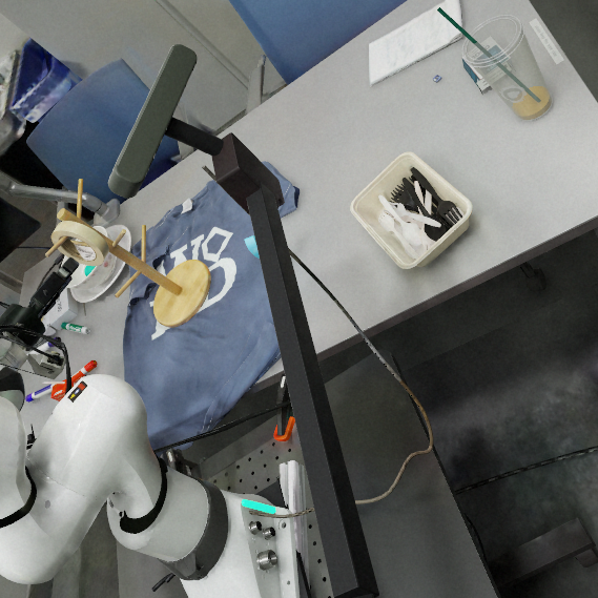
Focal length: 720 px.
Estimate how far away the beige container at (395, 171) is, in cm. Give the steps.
True size ≈ 15.0 cm
Edges: (379, 243), (445, 180)
Size in the image = √((445 - 379)² + (243 - 180)²) = 91 px
Distance from the camera = focal length · true size / size in the image = 720 · 15.0 / 91 = 118.7 cm
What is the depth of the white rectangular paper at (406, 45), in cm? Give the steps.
True size ≈ 21.5 cm
Edges: (368, 69), (461, 13)
Size in the image = √((461 - 368)² + (69 - 13)²) = 109 px
Distance from the camera = focal length · true size / size in the image = 720 · 21.5 / 109 = 142.0 cm
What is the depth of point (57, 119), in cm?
234.0
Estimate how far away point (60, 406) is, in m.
0.850
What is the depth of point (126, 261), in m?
1.484
